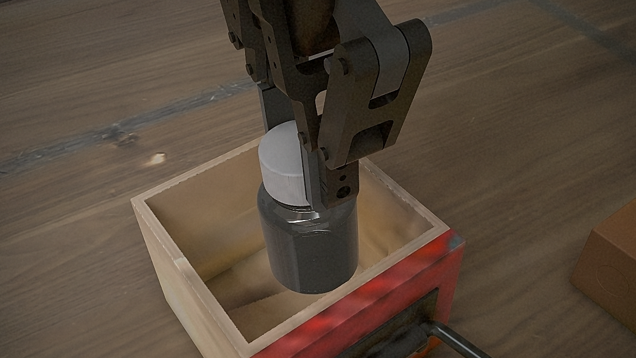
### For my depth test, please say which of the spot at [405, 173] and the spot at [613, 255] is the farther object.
the spot at [405, 173]

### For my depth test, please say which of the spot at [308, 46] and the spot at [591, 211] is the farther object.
the spot at [591, 211]

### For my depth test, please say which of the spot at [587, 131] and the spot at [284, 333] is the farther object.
the spot at [587, 131]

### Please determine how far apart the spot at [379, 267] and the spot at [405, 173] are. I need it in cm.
approximately 17.8 cm

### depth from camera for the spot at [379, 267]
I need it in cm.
approximately 26.7 cm

